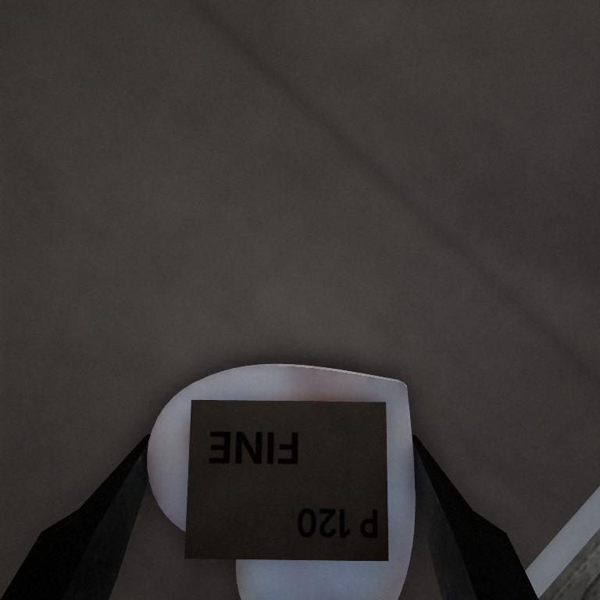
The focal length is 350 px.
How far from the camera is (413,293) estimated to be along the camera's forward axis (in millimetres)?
139

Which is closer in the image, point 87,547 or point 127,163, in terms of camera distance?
point 87,547

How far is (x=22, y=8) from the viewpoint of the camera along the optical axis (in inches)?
6.04

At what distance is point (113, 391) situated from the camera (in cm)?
13.5

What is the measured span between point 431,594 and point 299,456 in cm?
8.2

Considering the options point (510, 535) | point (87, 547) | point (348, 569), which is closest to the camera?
point (87, 547)

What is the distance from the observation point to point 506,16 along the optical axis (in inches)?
5.97

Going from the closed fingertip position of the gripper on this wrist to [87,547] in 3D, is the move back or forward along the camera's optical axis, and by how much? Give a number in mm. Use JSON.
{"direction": "back", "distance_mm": 42}

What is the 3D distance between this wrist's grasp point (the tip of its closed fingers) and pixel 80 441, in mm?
80

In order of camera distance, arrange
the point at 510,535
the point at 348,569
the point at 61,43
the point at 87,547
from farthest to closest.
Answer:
1. the point at 61,43
2. the point at 510,535
3. the point at 348,569
4. the point at 87,547

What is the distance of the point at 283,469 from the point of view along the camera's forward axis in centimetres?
10.2

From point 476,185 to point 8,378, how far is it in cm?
20.2

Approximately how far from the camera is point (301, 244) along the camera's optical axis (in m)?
0.14

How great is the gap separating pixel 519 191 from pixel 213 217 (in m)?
0.13

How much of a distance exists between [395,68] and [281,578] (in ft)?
0.63

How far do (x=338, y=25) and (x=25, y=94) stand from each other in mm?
138

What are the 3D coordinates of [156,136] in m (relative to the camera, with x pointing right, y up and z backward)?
(-0.060, 0.069, -0.147)

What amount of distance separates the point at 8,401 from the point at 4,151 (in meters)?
0.10

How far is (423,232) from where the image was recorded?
0.14m

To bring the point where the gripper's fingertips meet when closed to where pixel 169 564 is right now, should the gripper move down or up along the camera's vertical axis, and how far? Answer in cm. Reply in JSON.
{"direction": "down", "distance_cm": 5.6}

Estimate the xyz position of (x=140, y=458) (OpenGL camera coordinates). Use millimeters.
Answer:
(-46, -46, -101)

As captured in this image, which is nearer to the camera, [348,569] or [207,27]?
[348,569]

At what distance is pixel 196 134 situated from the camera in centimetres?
14.7

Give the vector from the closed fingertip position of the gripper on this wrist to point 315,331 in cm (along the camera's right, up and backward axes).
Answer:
(1.2, 2.9, -2.0)

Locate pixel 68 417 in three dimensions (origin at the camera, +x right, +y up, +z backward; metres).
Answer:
(-0.089, -0.045, -0.134)

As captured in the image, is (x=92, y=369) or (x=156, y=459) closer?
(x=156, y=459)

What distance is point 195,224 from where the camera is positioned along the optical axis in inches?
5.60
